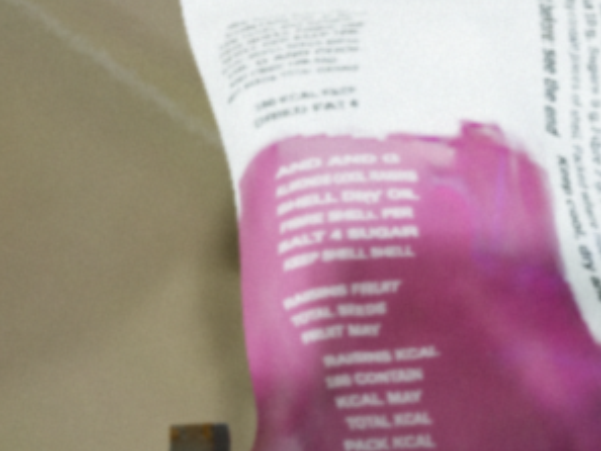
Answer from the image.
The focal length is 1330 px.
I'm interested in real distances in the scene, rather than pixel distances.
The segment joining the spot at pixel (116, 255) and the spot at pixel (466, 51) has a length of 203mm.
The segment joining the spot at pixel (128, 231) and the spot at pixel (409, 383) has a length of 228mm.
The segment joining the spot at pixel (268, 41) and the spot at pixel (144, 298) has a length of 189mm.
